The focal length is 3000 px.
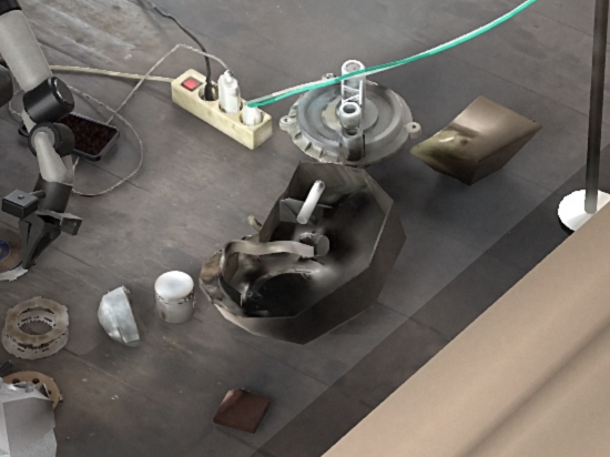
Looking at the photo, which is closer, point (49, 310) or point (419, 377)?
point (419, 377)

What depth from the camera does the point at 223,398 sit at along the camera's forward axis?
4.424 meters

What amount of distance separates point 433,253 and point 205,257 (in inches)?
13.81

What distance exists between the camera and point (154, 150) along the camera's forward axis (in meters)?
4.807

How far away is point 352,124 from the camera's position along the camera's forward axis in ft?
15.166

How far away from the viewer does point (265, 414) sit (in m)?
4.400

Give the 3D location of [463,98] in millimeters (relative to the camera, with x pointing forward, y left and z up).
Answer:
(4875, -257, 212)

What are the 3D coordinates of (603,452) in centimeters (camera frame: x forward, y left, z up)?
(338.3, -33.7, -25.2)

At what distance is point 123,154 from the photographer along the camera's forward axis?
15.753ft

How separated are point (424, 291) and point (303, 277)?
8.00 inches

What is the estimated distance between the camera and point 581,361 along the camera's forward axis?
11.425ft

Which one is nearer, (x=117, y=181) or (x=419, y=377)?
(x=419, y=377)

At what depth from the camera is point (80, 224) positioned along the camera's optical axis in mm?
4612

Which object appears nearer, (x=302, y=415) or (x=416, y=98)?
(x=302, y=415)

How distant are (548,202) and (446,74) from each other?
33.8cm

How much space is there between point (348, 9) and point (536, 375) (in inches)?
65.79

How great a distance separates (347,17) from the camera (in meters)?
5.025

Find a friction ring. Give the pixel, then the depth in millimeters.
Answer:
(56, 333), 4520 millimeters
